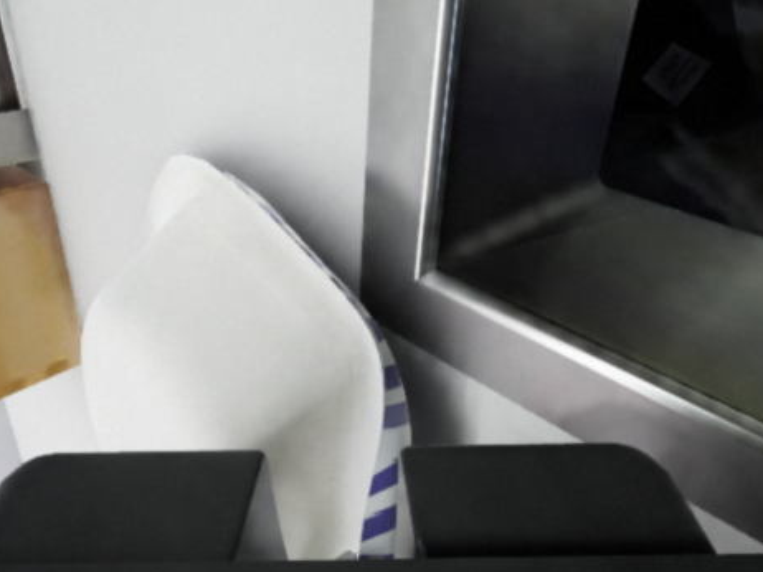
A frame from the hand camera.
How wide does the small white packet at (668, 68) measure? (Unit: cm) Leave out the unit. -> 2.5
Estimate the distance that separates the small white packet at (668, 68) and the metal napkin holder at (10, 128). (Unit: cm) Leave out the unit. -> 33.9
Which is closer to where the photo was taken from, the metal napkin holder at (10, 128) or the small white packet at (668, 68)? -> metal napkin holder
